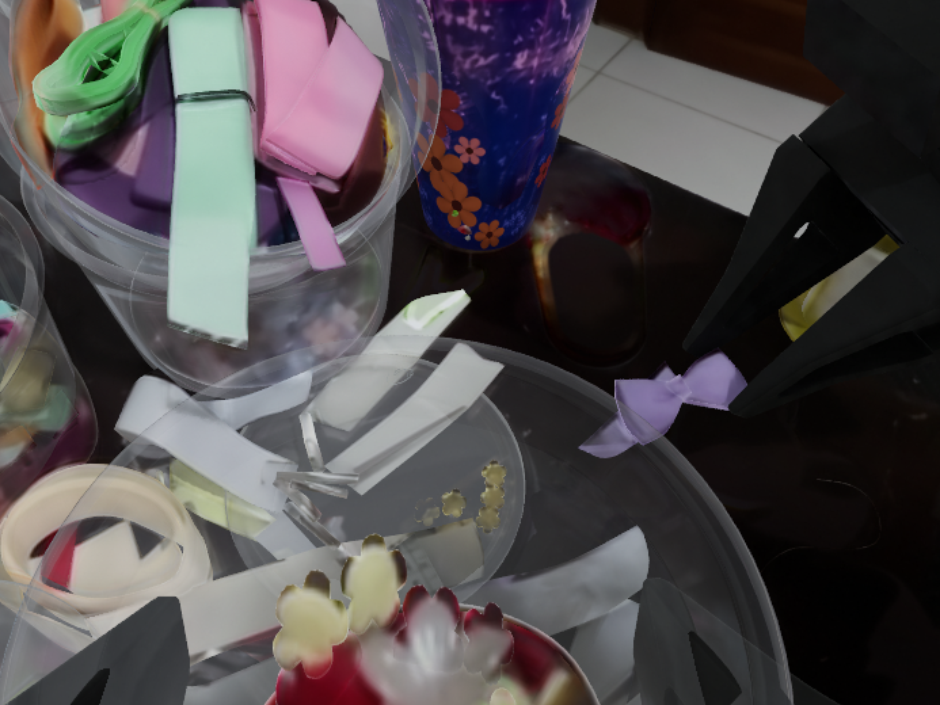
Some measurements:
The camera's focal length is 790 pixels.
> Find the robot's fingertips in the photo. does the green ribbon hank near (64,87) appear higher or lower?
Higher.
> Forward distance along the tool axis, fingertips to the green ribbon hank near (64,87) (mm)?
Approx. 159 mm.
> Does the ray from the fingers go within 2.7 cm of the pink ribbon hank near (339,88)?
No.
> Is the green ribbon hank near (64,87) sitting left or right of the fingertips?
Left.
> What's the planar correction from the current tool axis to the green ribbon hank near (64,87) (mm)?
103 mm left, 55 mm up.
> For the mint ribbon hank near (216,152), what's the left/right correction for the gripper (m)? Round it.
0.07 m left.
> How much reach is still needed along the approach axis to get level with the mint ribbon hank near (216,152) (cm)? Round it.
Approx. 18 cm.
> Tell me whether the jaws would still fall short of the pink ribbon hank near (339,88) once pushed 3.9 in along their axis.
Yes.
